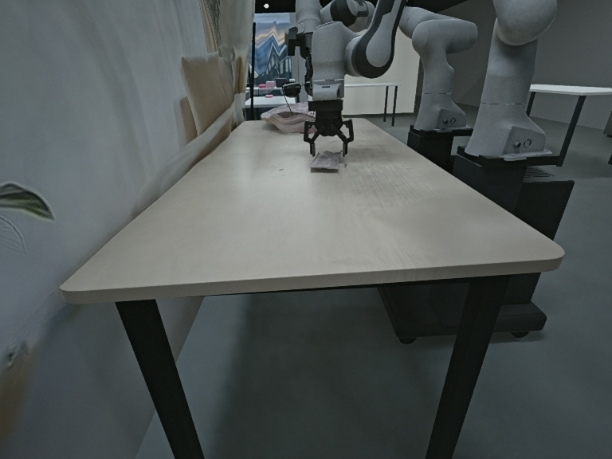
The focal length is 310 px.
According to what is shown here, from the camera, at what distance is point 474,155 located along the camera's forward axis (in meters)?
0.919

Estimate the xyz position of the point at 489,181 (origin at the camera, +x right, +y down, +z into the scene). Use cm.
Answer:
(52.9, -13.9, 90.2)

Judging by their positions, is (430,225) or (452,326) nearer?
(430,225)

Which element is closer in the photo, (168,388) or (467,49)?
(168,388)

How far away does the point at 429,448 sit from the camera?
0.807 m

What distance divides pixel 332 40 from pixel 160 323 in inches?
29.48

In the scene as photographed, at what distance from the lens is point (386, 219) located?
0.583m

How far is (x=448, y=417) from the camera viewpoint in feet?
2.278

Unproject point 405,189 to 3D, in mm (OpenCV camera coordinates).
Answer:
(230, -93, 726)

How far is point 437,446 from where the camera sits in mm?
757

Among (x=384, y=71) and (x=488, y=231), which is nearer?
(x=488, y=231)

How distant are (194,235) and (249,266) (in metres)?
0.152

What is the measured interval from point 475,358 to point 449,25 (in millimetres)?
1126

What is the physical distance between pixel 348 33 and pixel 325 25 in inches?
2.73

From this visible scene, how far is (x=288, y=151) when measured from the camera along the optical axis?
43.67 inches

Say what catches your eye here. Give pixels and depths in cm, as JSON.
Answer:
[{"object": "grey pouch", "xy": [333, 162], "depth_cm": 90.7}]

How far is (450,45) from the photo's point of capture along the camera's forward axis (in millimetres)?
1157

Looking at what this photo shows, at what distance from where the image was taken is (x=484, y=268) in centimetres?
44.8
